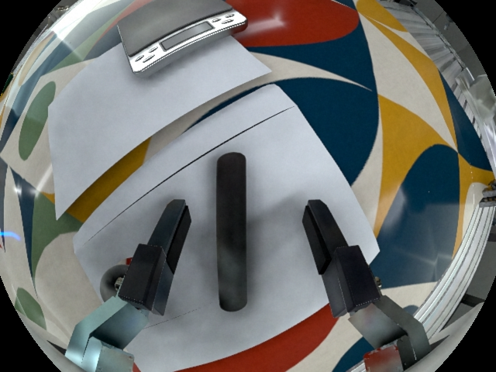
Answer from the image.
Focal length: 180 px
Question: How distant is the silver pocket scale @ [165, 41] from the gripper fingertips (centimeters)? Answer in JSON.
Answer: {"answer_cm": 14.7}

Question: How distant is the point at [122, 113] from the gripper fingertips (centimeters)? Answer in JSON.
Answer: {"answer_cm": 11.9}

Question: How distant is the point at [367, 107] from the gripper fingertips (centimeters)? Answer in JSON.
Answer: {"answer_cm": 12.8}

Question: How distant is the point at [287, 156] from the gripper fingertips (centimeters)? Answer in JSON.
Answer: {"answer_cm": 4.3}

